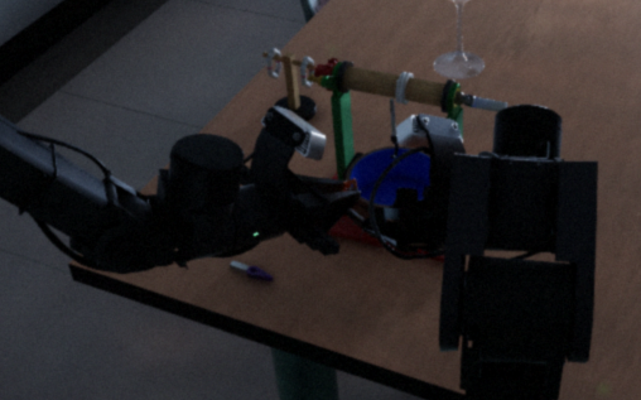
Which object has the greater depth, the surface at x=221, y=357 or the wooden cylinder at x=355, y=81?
It would be the surface at x=221, y=357.
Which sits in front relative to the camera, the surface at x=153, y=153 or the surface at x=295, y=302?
I'd say the surface at x=295, y=302.
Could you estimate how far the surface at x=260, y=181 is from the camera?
Maybe 37.4 inches.
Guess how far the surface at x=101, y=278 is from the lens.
Estimated at 46.2 inches.
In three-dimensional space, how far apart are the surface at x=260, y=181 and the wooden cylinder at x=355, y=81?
Estimated: 8.7 inches.
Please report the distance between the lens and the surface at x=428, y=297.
That's 43.3 inches.
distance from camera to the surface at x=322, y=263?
Its depth is about 45.5 inches.
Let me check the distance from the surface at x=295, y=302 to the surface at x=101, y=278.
Looks like 9.5 inches.
